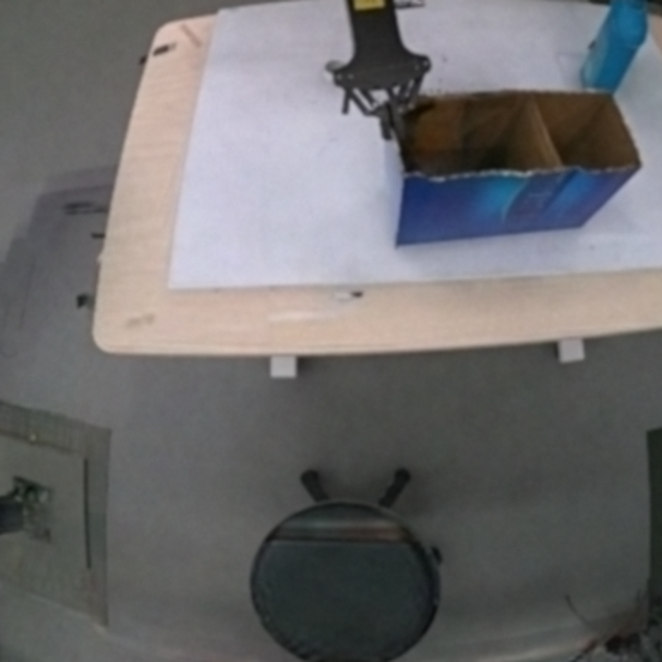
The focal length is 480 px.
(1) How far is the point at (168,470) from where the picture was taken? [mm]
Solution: 1204 millimetres
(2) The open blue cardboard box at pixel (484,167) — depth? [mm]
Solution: 548 millimetres
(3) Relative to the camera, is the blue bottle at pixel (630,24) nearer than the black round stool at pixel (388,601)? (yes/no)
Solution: yes
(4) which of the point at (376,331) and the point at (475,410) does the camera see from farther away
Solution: the point at (475,410)
